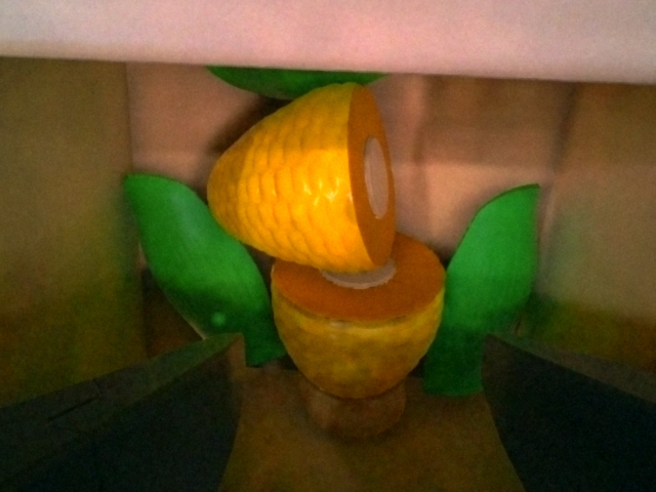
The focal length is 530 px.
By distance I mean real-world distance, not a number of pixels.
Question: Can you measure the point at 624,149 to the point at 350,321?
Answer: 6.1 cm

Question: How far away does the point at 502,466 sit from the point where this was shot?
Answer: 11.9 cm

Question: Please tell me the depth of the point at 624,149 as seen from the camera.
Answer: 9.9 cm

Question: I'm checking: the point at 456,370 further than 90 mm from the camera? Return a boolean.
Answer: True

